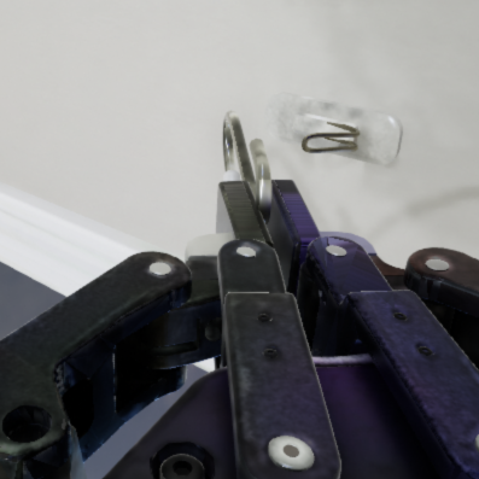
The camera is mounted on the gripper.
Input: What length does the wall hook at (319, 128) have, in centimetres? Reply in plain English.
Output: The estimated length of the wall hook at (319, 128) is 5.1 cm.
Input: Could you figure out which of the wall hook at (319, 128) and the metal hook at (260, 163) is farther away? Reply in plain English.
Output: Of the wall hook at (319, 128) and the metal hook at (260, 163), the more remote from the camera is the wall hook.
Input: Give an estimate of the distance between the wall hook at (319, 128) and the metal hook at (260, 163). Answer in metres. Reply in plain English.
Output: As the crow flies, the wall hook at (319, 128) to the metal hook at (260, 163) is 0.082 m.
